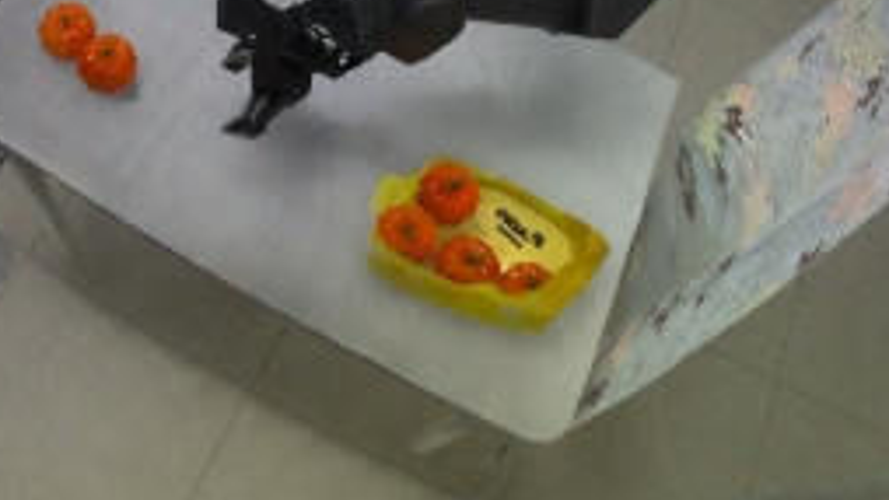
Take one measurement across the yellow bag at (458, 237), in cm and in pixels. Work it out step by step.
True size ≈ 29.6 cm
Opposite edges: (371, 200), (583, 291)
Size in the image = √((583 - 371)² + (291 - 200)²) = 231 px
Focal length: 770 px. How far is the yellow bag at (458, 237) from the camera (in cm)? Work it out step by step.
Depth = focal length × true size / size in the image = 770 × 29.6 / 231 = 98.7 cm
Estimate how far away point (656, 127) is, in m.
1.217
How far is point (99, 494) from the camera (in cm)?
137.0
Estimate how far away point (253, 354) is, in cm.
160.2
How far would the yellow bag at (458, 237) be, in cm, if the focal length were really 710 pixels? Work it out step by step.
Depth = focal length × true size / size in the image = 710 × 29.6 / 231 = 91.0 cm
